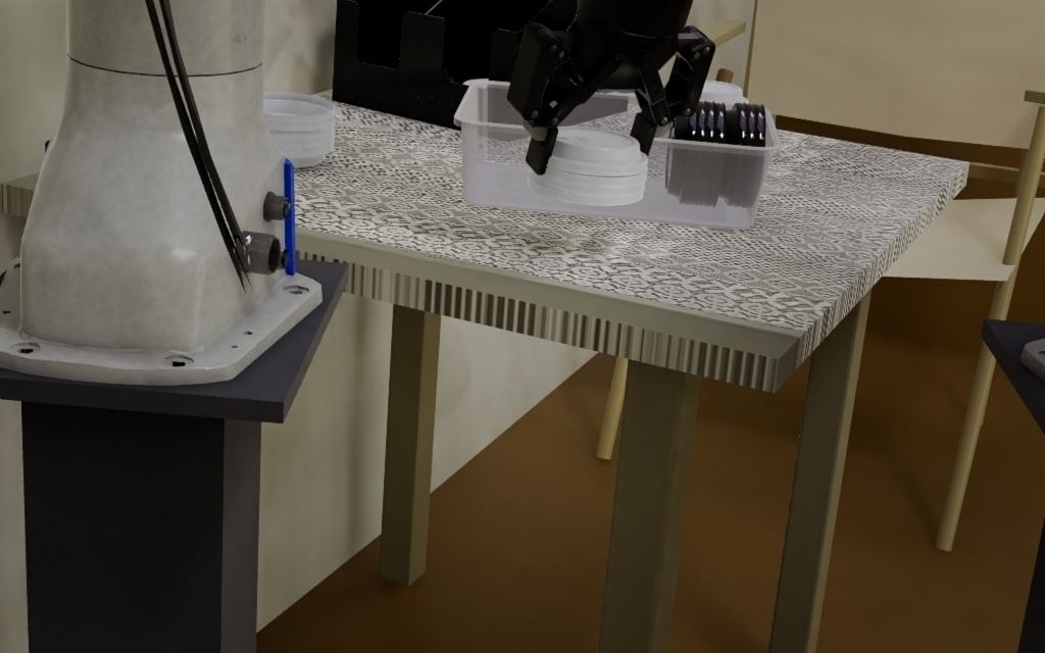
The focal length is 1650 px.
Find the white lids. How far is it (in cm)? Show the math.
Pixel: (603, 163)
Edge pixels: (548, 160), (646, 174)
Span in the image = √((646 − 548)² + (174 − 160)²) = 99 px
True span ≈ 7.2 cm
Distance from the camera = focal length × true span / span in the image = 1650 × 7.2 / 99 = 120.0 cm
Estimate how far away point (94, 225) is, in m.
0.87
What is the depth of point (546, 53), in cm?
107.6
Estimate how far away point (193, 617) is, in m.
0.96
